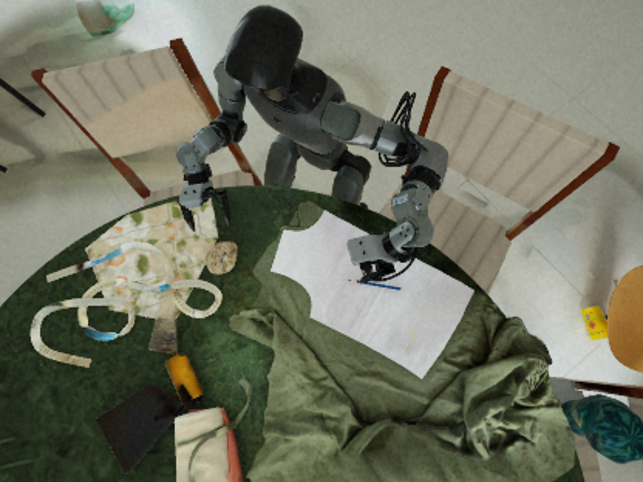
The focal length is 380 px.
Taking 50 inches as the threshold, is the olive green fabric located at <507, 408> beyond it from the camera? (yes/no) No.
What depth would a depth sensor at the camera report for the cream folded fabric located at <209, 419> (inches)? 33.9
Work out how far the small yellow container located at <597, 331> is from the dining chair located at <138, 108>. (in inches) 73.3
